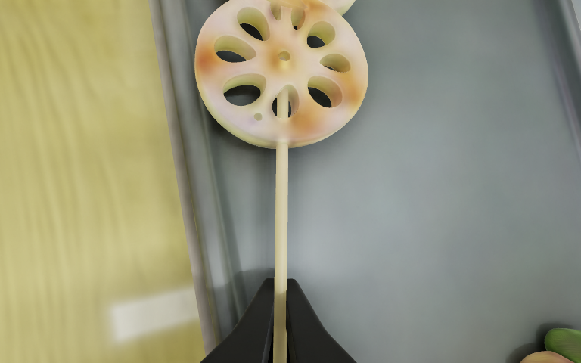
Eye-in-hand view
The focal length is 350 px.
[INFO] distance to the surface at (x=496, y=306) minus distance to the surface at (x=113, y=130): -0.032 meters
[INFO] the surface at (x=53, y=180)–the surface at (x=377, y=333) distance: 0.160 meters
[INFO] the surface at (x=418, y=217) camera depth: 0.143 meters
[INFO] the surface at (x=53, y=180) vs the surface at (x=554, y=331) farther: the surface at (x=53, y=180)
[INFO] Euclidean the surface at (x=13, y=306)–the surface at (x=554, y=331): 0.230 meters
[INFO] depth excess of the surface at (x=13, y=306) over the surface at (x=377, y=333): 0.025 meters
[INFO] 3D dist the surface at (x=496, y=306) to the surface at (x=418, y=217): 0.050 meters
